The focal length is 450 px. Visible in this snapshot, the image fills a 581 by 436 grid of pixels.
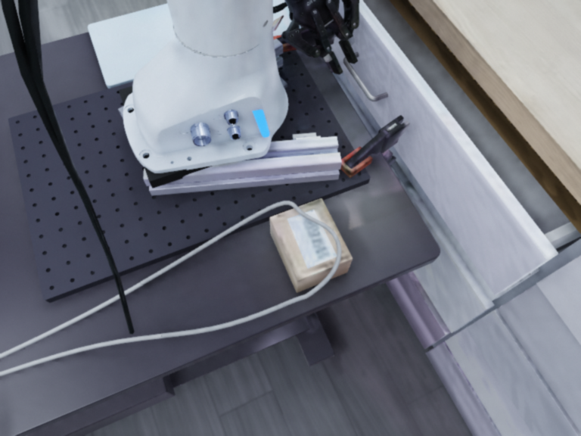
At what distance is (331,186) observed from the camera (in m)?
0.64

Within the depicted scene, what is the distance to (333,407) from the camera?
1.19m

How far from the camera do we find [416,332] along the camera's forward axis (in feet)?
3.79

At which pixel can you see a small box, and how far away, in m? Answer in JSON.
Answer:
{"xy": [306, 239], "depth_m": 0.561}

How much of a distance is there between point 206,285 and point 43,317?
203 mm

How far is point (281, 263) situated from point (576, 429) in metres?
0.53

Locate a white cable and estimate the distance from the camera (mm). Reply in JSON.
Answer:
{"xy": [196, 250], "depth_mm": 578}

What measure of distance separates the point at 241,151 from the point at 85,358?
1.036ft

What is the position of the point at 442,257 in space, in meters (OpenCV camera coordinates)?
(0.291, 0.076, 0.867)

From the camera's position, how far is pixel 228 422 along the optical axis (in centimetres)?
116.8

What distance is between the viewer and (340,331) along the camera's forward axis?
1.28 metres

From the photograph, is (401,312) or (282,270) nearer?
(282,270)

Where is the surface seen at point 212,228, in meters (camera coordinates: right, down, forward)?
(-0.105, 0.015, 0.608)

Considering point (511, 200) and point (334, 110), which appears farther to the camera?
point (334, 110)

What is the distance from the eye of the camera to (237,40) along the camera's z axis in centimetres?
46.5

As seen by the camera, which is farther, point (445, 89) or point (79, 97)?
point (445, 89)

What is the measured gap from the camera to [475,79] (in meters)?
0.62

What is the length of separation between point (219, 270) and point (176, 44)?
279mm

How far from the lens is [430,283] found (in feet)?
3.21
